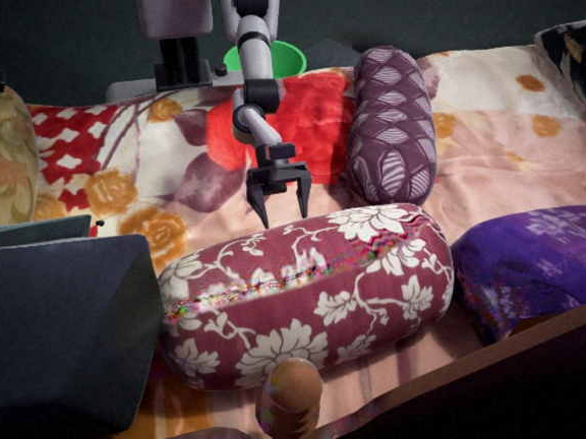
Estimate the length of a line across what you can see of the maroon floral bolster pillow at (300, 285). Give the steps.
Physical size ≈ 22.7 cm
Edge pixels: (283, 224), (324, 367)
Size in the image = √((324 - 283)² + (367 - 224)²) = 149 px
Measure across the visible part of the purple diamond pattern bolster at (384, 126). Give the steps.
Physical size ≈ 17.8 cm
Edge pixels: (351, 126), (435, 126)
Size in the image = 435 - 351 = 84 px
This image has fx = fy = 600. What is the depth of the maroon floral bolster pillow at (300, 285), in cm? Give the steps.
Distance = focal length × physical size / size in the image = 600 × 22.7 / 149 = 91.4 cm
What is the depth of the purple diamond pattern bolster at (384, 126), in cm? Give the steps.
Distance = focal length × physical size / size in the image = 600 × 17.8 / 84 = 127.1 cm
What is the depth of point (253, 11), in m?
1.218
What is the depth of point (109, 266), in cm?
76.7
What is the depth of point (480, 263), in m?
0.965
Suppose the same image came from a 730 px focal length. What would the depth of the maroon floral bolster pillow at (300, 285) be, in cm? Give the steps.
Distance = focal length × physical size / size in the image = 730 × 22.7 / 149 = 111.2 cm
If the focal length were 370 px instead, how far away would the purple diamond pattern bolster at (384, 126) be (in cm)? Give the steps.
Distance = focal length × physical size / size in the image = 370 × 17.8 / 84 = 78.4 cm
